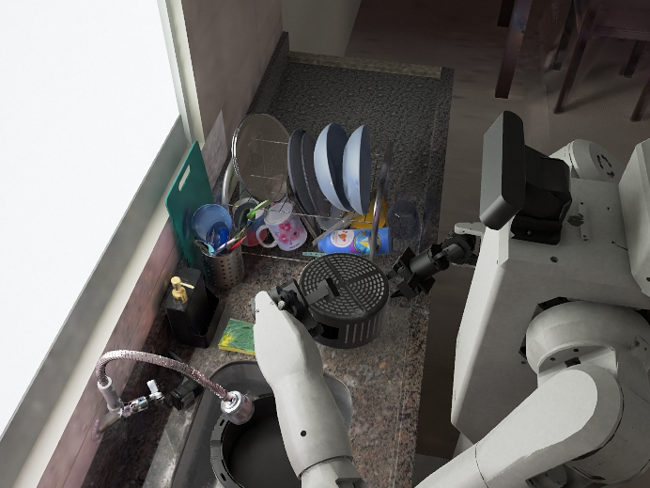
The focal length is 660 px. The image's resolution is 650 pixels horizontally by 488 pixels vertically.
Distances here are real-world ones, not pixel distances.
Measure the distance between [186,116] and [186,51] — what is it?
0.161 metres

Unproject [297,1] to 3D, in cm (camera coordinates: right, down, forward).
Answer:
(-10.1, -88.5, 241.0)

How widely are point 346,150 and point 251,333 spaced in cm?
46.8

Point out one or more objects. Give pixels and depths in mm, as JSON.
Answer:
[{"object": "glass pan lid", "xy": [255, 171], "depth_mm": 1557}, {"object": "light blue dish", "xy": [357, 151], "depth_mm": 1438}, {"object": "flexible faucet spout", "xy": [233, 402], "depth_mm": 1162}, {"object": "black soap dispenser caddy", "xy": [183, 306], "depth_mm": 1405}, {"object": "wire dish rack", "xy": [387, 154], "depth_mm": 1569}]

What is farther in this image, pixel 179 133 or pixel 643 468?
pixel 179 133

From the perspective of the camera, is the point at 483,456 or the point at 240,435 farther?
the point at 240,435

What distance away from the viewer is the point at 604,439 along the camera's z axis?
0.718 meters

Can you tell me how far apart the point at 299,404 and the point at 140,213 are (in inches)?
22.30

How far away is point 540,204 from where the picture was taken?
2.607 ft

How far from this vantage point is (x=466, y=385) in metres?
1.010

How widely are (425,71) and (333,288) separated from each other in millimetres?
1157

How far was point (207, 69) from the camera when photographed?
1.553 metres

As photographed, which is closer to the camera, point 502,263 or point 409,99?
point 502,263

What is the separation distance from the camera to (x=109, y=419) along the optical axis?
121.3 centimetres

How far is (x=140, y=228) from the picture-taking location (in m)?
1.392

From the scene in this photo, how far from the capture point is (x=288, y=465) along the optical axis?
57.97 inches

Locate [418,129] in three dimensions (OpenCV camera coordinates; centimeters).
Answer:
(29.0, -35.5, 204.4)

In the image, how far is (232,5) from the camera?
1673 millimetres
